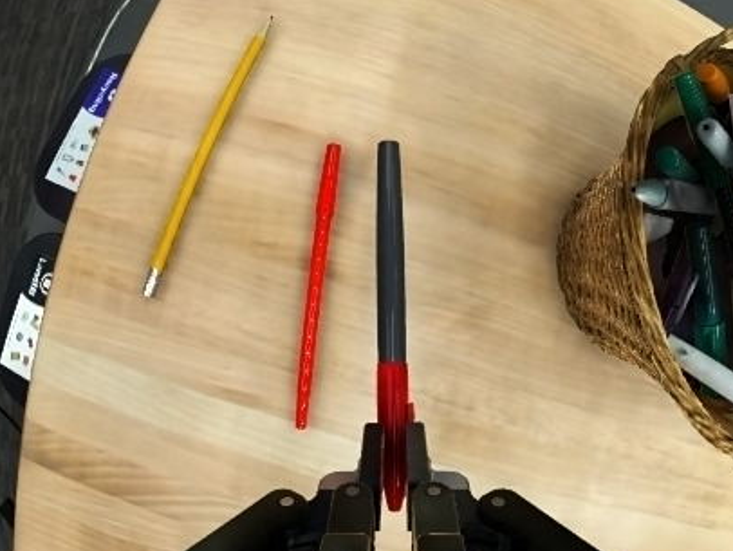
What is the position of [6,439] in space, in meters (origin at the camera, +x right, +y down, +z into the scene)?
(-1.078, 0.433, 1.215)

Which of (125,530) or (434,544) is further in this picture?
(125,530)

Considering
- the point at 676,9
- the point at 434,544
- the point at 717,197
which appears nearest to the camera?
the point at 434,544

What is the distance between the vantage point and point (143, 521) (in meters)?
0.261

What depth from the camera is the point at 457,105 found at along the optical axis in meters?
0.284

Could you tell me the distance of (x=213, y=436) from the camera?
26.6 cm

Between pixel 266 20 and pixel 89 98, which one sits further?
pixel 89 98

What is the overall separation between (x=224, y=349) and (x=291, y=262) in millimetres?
59

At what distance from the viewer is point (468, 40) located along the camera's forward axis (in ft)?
0.944

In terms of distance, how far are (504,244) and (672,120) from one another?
11.5cm

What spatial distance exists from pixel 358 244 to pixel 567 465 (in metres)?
0.174

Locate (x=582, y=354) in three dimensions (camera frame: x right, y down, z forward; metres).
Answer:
(0.123, 0.043, 0.274)

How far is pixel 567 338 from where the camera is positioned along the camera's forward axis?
0.902 feet

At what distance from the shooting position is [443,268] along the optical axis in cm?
27.6

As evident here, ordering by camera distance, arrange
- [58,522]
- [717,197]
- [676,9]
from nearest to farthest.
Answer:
[717,197], [58,522], [676,9]

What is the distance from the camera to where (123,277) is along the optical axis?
0.272 m

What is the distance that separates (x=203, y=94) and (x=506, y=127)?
0.574 feet

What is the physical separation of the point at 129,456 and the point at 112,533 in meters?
0.054

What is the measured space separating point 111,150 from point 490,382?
258 millimetres

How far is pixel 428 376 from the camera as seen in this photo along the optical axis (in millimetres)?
271

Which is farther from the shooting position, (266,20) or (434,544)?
(266,20)

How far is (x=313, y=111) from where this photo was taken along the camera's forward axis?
0.925 ft

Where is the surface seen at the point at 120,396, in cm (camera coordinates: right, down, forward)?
(-14.2, 6.4, 26.7)
